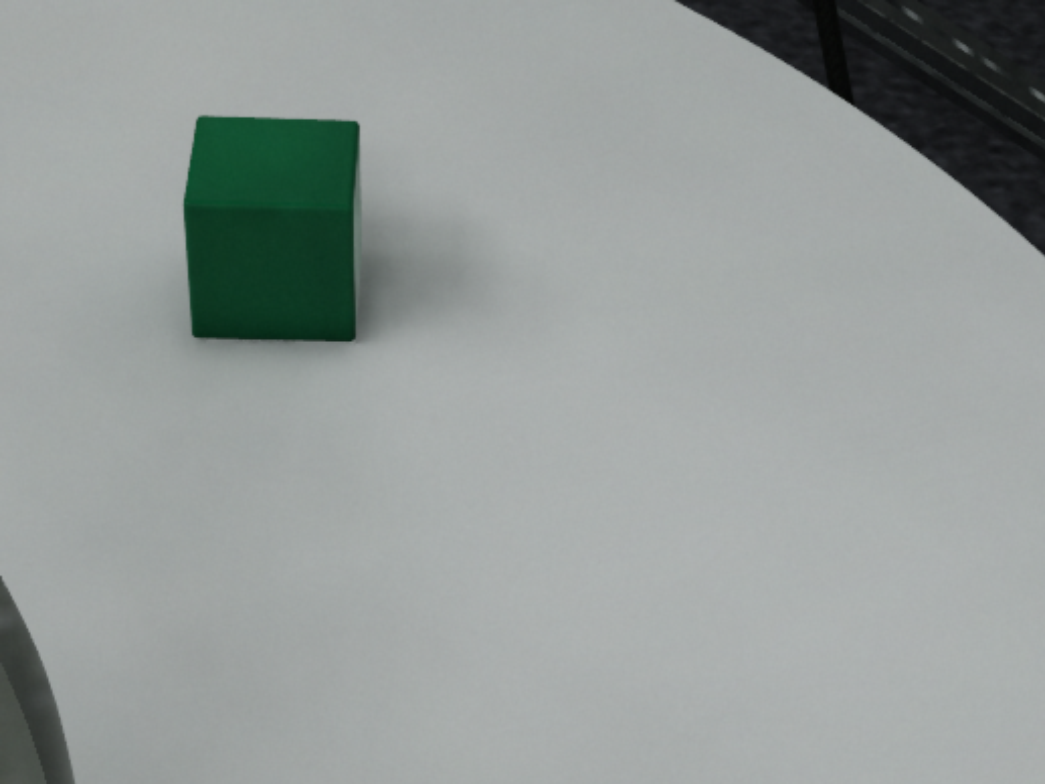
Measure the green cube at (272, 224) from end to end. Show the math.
Physical size ~ 6.8 cm
Edge pixels: (272, 117), (272, 338)
Apparent size = 338 - 117 = 221 px
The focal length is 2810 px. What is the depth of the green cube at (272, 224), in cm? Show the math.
Distance = focal length * physical size / apparent size = 2810 * 6.8 / 221 = 86.5 cm
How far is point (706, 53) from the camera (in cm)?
100.5
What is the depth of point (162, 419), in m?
0.82
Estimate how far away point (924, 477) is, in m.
0.83
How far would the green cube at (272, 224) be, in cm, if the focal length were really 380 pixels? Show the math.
Distance = focal length * physical size / apparent size = 380 * 6.8 / 221 = 11.7 cm
